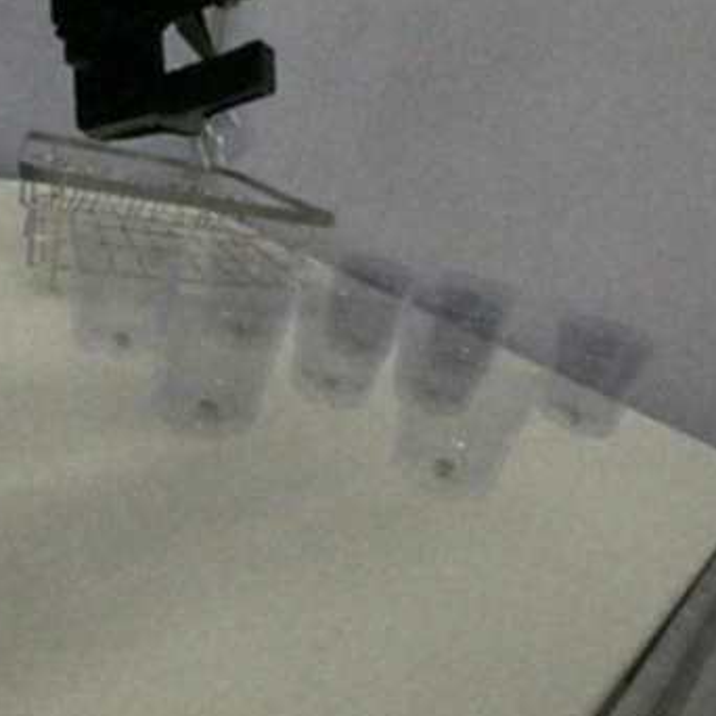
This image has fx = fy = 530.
distance the wire dish rack seen at 128,189 to the clear cup seen at 333,323 (meters) ... 0.237
the clear cup seen at 333,323 real width (meters) ... 0.071
longest extent of the clear cup seen at 333,323 (meters) ... 0.114
